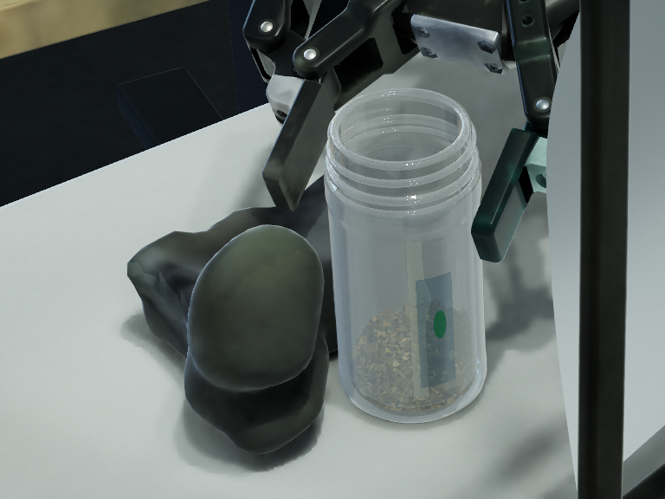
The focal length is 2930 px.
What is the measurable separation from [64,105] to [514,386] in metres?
1.751

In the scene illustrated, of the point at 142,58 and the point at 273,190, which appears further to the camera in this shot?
the point at 142,58

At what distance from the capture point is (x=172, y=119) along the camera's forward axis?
8.132 ft

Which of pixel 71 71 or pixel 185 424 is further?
pixel 71 71

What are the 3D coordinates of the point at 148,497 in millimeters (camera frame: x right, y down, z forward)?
(-57, 77, 906)

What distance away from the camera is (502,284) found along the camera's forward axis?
98.3cm

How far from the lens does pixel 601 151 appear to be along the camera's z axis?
72.3 cm

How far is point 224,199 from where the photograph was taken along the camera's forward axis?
1.032 metres

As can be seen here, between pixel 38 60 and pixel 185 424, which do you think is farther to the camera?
pixel 38 60

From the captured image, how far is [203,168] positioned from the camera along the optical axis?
3.441 feet

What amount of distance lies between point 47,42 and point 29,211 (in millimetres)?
358

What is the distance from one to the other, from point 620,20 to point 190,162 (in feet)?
1.204

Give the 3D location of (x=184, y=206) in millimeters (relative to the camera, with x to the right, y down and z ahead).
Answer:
(-52, -15, 1030)

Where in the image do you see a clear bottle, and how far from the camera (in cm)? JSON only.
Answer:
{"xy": [421, 219], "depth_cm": 87.5}

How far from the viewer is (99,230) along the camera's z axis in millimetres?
1022

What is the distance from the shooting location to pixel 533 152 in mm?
900

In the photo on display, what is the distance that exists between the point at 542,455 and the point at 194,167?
0.202 metres

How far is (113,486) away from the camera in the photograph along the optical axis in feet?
2.989

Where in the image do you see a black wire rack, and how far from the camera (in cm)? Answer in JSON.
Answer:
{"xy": [596, 50], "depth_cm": 70.5}
